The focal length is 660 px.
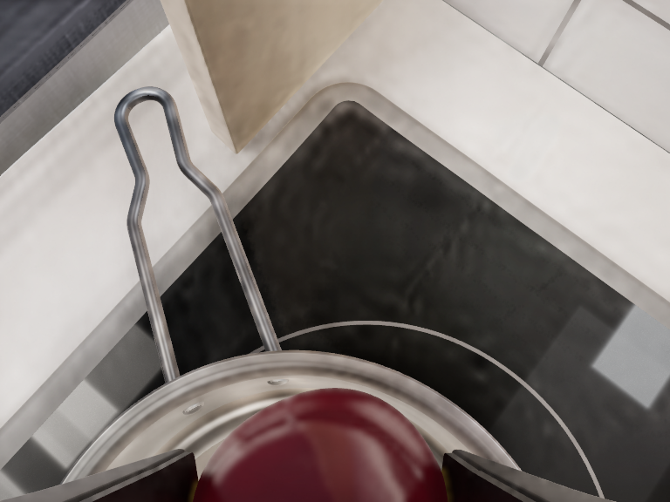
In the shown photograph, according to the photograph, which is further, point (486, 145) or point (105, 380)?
point (486, 145)

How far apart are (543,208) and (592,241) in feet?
0.049

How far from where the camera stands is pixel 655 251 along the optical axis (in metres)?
0.168

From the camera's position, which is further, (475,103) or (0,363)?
(475,103)

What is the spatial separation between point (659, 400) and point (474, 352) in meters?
0.044

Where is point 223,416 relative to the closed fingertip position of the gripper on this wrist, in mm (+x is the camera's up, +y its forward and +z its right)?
(-4, 51, -22)

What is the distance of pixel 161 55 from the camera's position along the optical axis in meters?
0.183

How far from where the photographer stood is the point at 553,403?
0.501ft

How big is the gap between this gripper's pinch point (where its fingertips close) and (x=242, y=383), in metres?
0.036

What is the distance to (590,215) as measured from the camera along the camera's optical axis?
171 mm

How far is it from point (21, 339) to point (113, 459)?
0.174 ft

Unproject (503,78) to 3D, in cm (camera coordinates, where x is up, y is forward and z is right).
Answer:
(4.7, 18.2, 4.6)

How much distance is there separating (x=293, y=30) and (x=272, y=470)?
0.109 m

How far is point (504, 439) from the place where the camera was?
150 millimetres

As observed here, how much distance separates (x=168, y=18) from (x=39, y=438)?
0.096 m

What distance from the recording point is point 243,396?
14.7cm

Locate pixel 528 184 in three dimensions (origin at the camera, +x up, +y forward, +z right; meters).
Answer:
(0.017, 0.173, 0.050)

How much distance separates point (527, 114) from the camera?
0.179 metres

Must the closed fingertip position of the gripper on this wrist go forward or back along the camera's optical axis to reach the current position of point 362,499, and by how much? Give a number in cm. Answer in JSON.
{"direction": "back", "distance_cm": 2.8}

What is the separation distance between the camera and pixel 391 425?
0.093m

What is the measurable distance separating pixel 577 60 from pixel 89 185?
0.131m

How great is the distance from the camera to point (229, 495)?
7.9 centimetres

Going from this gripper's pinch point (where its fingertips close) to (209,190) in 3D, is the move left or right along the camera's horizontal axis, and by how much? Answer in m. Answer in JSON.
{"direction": "left", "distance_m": 0.023}

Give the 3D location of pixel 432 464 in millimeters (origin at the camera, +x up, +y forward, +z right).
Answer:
(-30, 93, 14)

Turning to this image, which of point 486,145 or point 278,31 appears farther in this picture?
point 486,145
